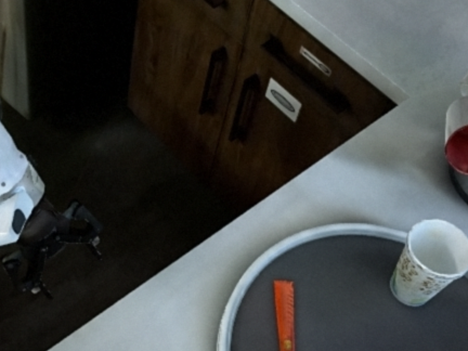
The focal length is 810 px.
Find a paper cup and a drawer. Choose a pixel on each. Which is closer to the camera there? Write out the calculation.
Paper cup: at (441, 250), depth ≈ 116.1 cm
Drawer: at (328, 79), depth ≈ 160.8 cm
Comparison: 116.1 < 160.8
Answer: paper cup
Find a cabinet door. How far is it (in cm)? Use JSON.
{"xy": [187, 68], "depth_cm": 201.2}
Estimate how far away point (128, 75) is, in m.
2.53
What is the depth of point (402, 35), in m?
1.56
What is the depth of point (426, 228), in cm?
113.9
